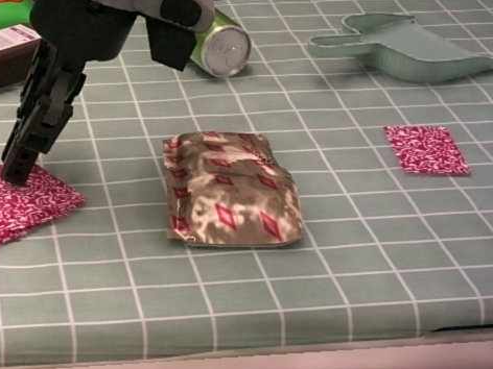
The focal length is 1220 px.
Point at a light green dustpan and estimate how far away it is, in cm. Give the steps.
Position in the image: (418, 52)
Edges: (341, 28), (484, 70)
Apparent size = sqrt((484 - 341)^2 + (70 - 28)^2) = 149 px
True size: about 14.3 cm
Distance from the camera = focal length * true size / apparent size = 1220 * 14.3 / 149 = 117.1 cm
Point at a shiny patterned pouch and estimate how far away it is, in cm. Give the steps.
Position in the image: (238, 176)
Edges: (167, 192), (295, 186)
Apparent size = sqrt((295 - 167)^2 + (192 - 186)^2) = 128 px
True size: about 9.7 cm
Distance from the camera = focal length * true size / apparent size = 1220 * 9.7 / 128 = 92.5 cm
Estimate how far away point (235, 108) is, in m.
1.116
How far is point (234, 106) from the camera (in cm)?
111.9
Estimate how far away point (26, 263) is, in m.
0.883
